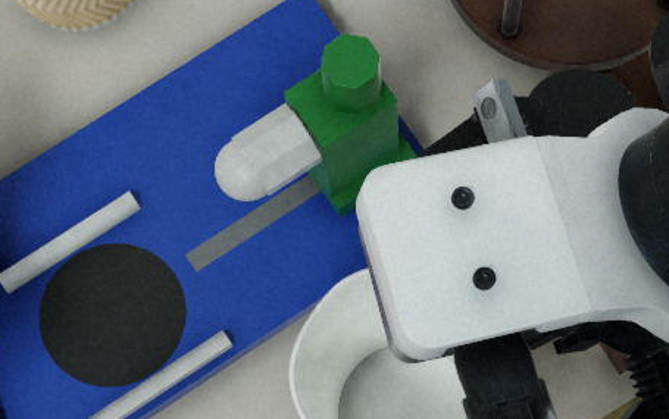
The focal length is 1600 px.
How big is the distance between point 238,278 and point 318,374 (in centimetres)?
6.6

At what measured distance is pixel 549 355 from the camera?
586mm

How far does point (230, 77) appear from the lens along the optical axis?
0.611 metres

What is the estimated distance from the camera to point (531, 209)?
38.3 cm

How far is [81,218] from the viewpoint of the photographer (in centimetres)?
59.7

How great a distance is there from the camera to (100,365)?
1.905 ft

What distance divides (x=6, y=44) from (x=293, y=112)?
0.507 feet

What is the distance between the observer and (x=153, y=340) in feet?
1.910

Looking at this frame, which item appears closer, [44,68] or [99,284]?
[99,284]

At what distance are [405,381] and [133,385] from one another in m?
0.098

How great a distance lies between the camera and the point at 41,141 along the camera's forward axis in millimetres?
620

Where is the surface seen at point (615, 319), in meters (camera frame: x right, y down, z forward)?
(0.070, 0.027, 0.393)

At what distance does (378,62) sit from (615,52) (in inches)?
5.34

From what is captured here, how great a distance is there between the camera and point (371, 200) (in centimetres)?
37.8

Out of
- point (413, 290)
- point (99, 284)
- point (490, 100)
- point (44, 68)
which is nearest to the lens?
point (413, 290)

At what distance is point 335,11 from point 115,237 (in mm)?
125

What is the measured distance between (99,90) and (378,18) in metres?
0.112

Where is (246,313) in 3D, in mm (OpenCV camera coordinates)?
(-32, 38, 584)

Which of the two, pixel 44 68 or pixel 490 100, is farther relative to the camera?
pixel 44 68

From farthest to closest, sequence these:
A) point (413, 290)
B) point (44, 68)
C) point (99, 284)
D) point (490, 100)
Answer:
1. point (44, 68)
2. point (99, 284)
3. point (490, 100)
4. point (413, 290)

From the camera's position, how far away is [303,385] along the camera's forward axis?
514 mm

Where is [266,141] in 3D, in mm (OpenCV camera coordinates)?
(-22, -22, 531)
